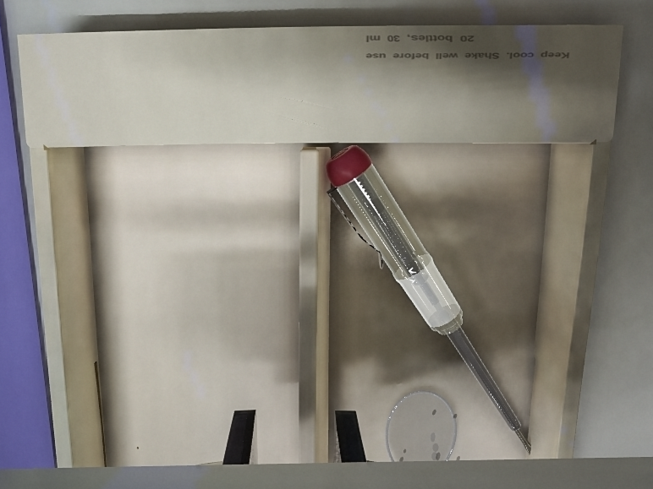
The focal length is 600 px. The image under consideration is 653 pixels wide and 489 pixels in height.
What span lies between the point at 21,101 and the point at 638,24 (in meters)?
0.21

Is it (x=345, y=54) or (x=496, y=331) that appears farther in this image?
(x=496, y=331)

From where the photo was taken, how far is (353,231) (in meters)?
0.22

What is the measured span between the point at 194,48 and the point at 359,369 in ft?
0.43

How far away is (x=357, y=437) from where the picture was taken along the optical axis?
0.18 meters

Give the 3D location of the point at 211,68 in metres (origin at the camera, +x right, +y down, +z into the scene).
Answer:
(-0.035, -0.054, 0.179)

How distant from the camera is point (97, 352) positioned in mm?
224

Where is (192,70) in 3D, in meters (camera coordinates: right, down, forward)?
(-0.041, -0.053, 0.179)

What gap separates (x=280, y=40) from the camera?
0.585 feet

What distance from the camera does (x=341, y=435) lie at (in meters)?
0.18

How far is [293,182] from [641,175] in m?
0.12

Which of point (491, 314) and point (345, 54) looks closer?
point (345, 54)

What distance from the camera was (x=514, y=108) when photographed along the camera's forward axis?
0.19m

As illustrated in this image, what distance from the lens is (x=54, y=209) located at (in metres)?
0.19

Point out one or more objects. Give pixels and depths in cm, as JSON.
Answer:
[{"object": "clear plastic spoon", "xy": [417, 436], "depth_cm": 23.4}, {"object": "clear screwdriver", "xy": [391, 225], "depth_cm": 20.2}]

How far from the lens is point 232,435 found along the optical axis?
0.18m

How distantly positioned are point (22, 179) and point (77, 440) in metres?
0.10

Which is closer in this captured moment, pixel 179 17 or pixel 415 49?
pixel 415 49
